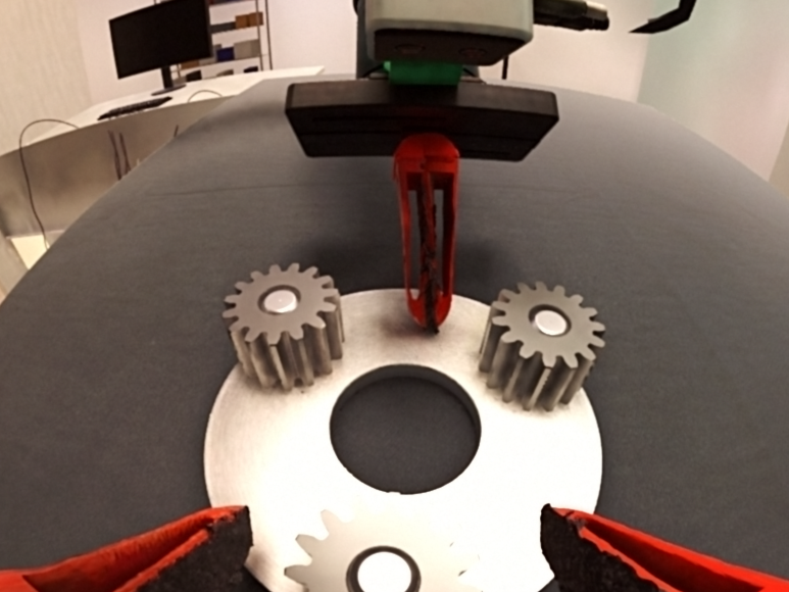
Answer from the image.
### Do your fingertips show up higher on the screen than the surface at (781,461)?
No.

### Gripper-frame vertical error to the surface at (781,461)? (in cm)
1.7 down

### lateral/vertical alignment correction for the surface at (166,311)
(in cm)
11.5 left, 5.8 up

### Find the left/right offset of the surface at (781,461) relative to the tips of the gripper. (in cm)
17.4 right

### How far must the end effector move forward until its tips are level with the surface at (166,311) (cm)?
9.3

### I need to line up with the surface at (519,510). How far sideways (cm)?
3.7 right

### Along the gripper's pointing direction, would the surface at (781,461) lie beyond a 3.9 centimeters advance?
No.

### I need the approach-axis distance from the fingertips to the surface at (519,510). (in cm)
2.7

